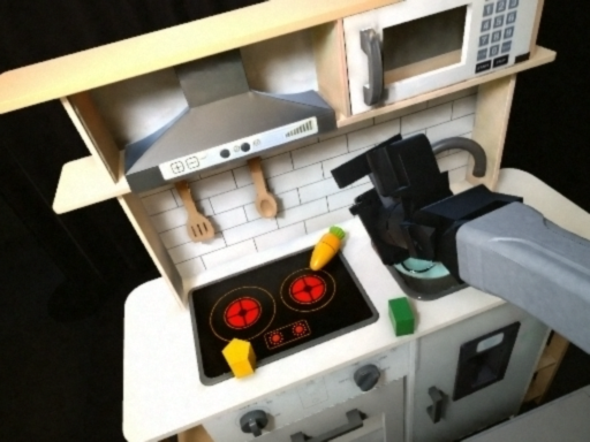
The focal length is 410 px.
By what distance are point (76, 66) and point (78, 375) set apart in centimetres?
114.8

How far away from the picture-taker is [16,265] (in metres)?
1.78

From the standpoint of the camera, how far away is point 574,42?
1536 mm

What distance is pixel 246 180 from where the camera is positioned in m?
0.67

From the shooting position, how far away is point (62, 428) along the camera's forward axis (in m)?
1.17

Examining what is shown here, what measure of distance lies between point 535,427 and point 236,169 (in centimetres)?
57.2

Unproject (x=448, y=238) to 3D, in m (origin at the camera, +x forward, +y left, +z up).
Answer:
(0.335, -0.125, -0.015)

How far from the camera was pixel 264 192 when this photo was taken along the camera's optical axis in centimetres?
66.7

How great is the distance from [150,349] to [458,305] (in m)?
0.48

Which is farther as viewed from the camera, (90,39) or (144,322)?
(90,39)

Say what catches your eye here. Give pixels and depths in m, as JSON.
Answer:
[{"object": "green block", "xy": [398, 311], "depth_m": 0.577}, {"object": "wooden slotted spatula", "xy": [189, 206], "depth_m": 0.642}, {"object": "wooden spoon", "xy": [269, 202], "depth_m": 0.681}, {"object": "tap spout", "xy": [445, 145], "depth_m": 0.688}, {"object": "carrot", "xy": [318, 263], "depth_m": 0.688}, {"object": "microwave", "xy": [458, 46], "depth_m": 0.548}]

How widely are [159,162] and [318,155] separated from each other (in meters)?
0.28

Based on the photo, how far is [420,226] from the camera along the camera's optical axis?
0.36 m

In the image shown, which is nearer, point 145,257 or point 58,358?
point 58,358

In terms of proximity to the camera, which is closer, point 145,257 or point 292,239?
point 292,239

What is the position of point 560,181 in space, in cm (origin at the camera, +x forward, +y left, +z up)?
(158.2, -102.1, 15.3)

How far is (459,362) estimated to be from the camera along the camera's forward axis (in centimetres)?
69.3

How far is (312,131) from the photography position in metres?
0.54
